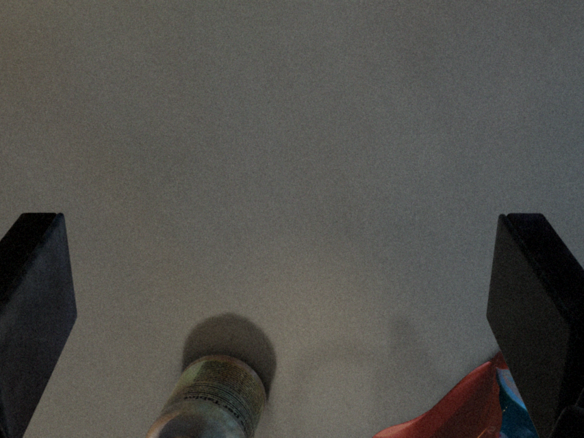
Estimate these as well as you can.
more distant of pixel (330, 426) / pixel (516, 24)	pixel (330, 426)
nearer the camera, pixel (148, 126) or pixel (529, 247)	pixel (529, 247)
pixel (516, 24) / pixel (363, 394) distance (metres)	0.228
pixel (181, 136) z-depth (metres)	0.431
